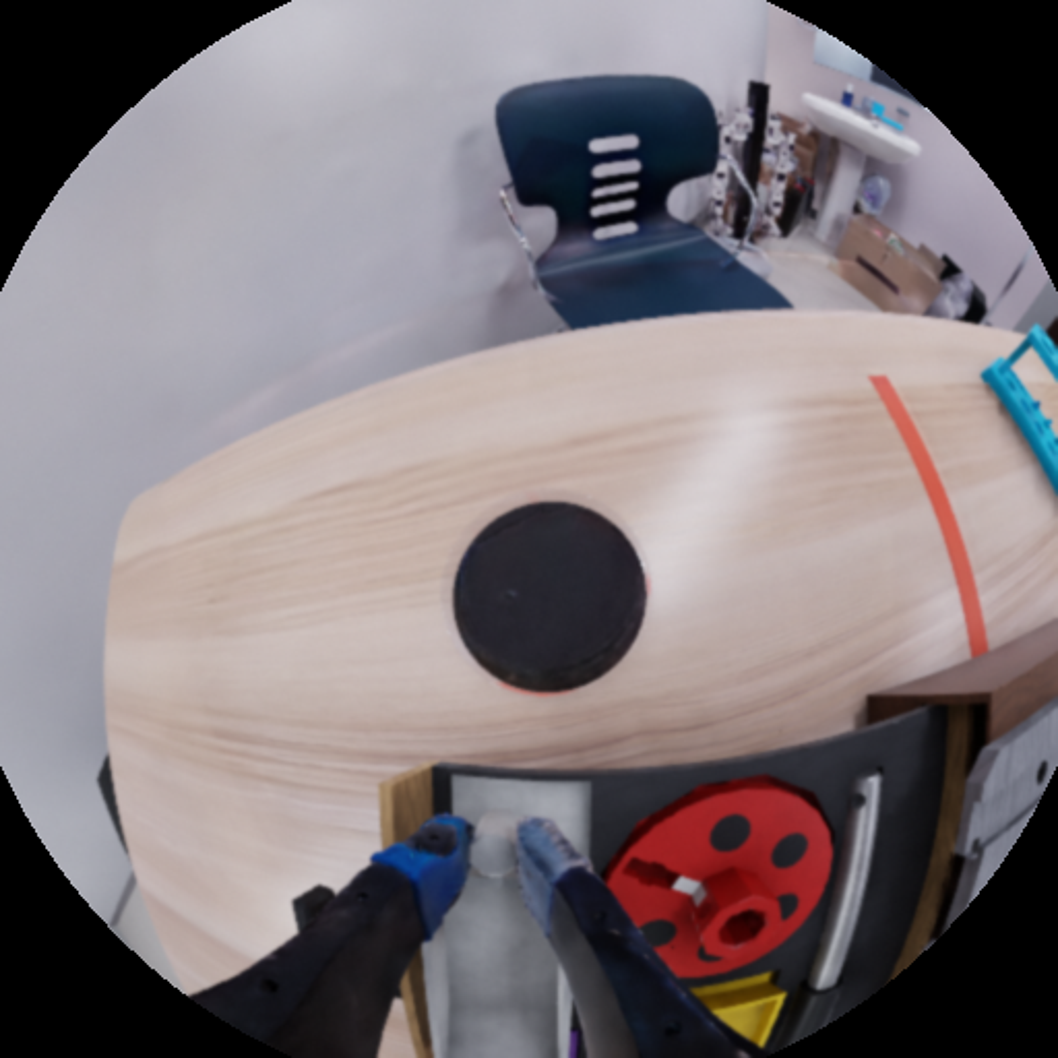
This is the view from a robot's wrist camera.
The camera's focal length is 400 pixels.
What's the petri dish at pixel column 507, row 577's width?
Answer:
Approx. 91 millimetres.
